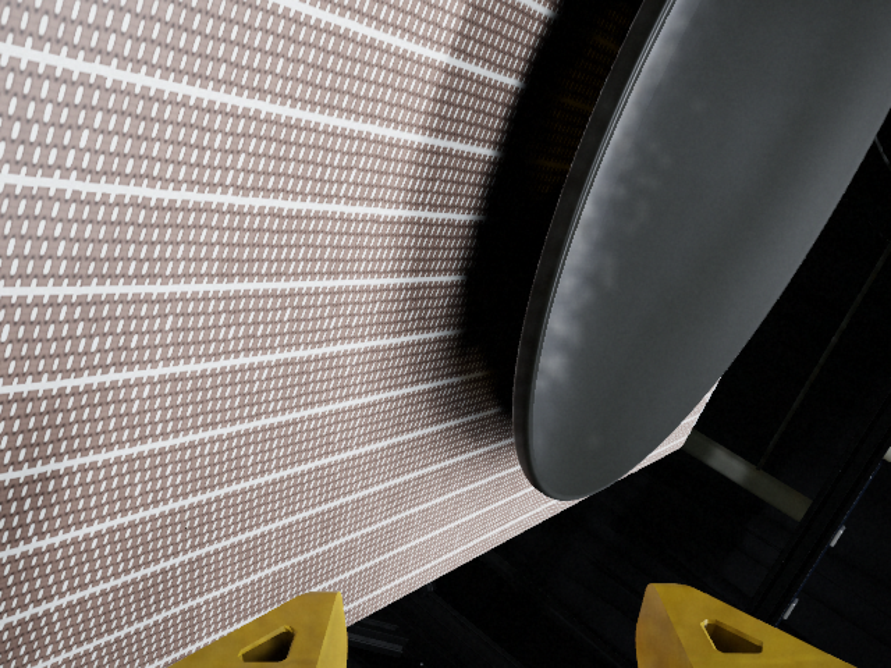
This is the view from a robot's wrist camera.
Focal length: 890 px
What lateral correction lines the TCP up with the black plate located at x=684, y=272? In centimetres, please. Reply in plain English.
I'd say 6.2 centimetres to the right.
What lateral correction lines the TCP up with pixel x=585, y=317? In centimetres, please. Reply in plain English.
I'd say 2.5 centimetres to the right.
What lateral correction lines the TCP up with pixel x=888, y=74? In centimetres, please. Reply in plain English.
I'd say 13.5 centimetres to the right.
